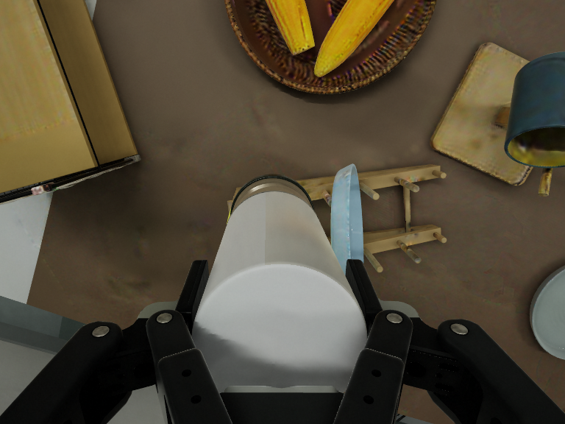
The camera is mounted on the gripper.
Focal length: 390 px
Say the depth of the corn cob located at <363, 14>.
50 cm.
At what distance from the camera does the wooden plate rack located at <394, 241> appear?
59 cm.
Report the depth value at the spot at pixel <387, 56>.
55 cm.
